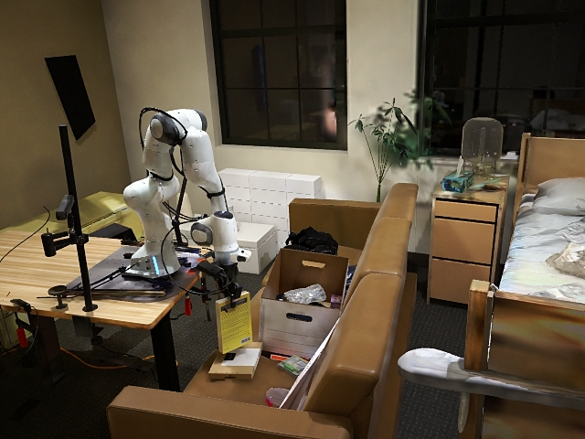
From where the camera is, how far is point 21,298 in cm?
201.8

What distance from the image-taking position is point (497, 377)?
4.641 ft

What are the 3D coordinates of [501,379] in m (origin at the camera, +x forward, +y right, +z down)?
(1.408, 0.564, 0.431)

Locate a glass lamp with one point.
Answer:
(477, 143)

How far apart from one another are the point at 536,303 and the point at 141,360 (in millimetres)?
2102

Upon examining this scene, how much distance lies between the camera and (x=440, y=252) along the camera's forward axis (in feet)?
10.288

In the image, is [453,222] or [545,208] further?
[453,222]

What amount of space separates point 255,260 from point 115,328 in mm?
1063

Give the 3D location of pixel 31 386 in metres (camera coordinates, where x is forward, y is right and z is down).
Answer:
(2.694, -1.349, 0.862)

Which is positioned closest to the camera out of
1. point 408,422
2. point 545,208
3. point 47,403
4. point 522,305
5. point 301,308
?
point 522,305

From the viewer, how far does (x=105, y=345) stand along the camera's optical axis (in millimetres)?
3018

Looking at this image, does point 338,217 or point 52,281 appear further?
point 338,217

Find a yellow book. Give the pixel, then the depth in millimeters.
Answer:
(233,327), 1946 millimeters

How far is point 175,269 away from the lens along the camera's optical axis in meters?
2.116

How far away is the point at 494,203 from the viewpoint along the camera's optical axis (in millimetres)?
2917

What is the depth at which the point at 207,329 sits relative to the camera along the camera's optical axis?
3126mm

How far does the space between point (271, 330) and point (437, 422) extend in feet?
2.980

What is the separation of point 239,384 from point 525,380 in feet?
3.134

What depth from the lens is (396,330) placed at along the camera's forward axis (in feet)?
8.227
